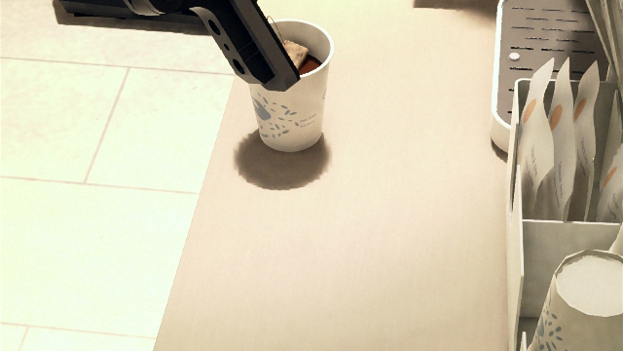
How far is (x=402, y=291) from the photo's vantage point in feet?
3.161

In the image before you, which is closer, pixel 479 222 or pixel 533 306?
pixel 533 306

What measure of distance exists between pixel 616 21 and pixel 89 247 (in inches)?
56.74

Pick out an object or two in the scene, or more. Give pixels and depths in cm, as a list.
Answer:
- white packets (540,147): 88.8 cm
- water dispenser drip tray (500,127): 104.8 cm

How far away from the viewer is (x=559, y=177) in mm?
884

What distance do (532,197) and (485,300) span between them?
0.100m

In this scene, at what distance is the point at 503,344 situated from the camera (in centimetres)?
92.5

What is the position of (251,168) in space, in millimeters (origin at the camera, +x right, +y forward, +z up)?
(-48, 1061, 6)

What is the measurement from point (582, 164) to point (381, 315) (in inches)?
7.06

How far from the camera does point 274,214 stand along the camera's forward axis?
3.356 ft

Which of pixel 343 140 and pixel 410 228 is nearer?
pixel 410 228

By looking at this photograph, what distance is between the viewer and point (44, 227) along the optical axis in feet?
7.370

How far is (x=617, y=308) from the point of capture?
0.754 m

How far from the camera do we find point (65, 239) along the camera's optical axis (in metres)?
2.225

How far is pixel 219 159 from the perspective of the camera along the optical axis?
3.509ft

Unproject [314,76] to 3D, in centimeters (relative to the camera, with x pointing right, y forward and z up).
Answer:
(0.3, 101.6, 7.6)

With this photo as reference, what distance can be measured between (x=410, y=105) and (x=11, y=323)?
3.853 ft

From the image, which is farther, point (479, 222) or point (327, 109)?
point (327, 109)
